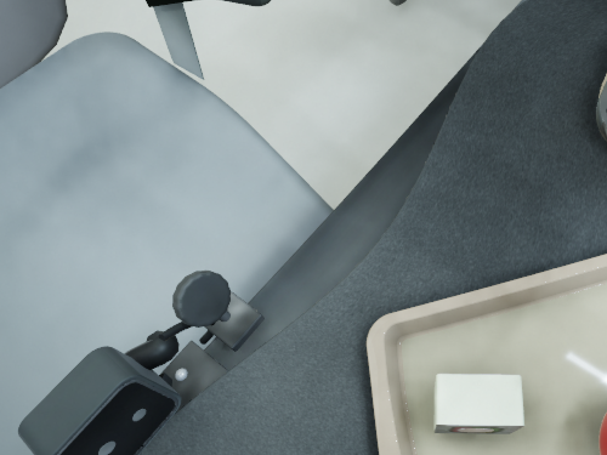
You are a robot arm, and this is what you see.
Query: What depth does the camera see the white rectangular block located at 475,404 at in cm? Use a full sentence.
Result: From the viewpoint of this photo, the white rectangular block located at 475,404 is 21.9 centimetres away.
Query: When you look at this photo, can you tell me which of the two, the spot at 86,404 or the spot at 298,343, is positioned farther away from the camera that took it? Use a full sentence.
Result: Looking at the spot at 86,404 and the spot at 298,343, the one further back is the spot at 298,343.
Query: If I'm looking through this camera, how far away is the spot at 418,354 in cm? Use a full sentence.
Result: Relative to the camera, the spot at 418,354 sits at a depth of 27.0 centimetres.
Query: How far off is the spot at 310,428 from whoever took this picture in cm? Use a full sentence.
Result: In this image, the depth of the spot at 310,428 is roughly 27.1 centimetres.
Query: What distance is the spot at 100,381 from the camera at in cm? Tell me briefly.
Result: The camera depth at the spot at 100,381 is 25.3 centimetres.
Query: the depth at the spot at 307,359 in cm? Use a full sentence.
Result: From where the picture was taken, the spot at 307,359 is about 28.6 centimetres away.
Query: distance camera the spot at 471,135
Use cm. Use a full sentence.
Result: The distance from the camera to the spot at 471,135 is 32.4 centimetres.
